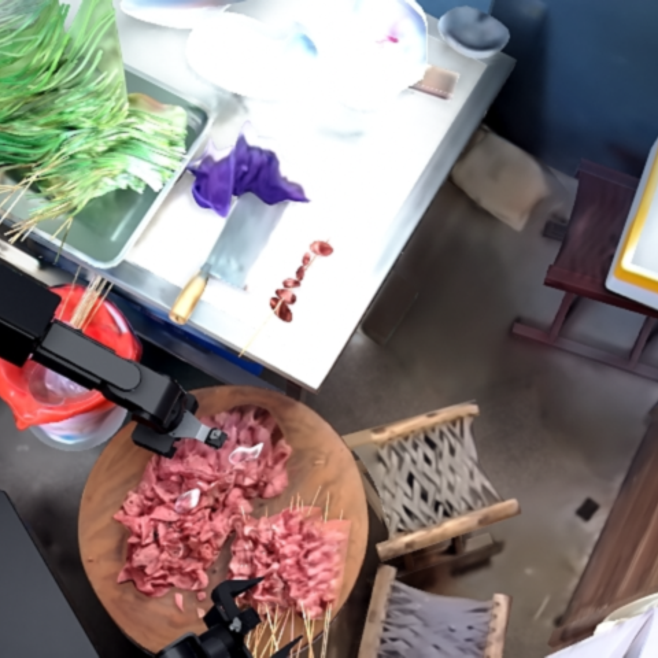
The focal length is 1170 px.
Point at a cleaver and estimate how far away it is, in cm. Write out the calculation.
Position in the image: (254, 241)
Endpoints: (209, 248), (259, 277)
Apparent span = √((259 - 209)² + (277 - 248)²) = 58 px
Real span ≈ 9.7 cm
Depth = focal length · real span / apparent span = 1170 · 9.7 / 58 = 195.7 cm
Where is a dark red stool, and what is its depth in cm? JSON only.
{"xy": [606, 214], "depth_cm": 234.5}
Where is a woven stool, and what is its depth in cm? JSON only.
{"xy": [413, 505], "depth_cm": 213.2}
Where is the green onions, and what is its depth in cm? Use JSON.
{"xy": [39, 114], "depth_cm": 187.1}
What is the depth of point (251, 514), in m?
1.981
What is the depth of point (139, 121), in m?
1.956
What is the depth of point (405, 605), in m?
2.071
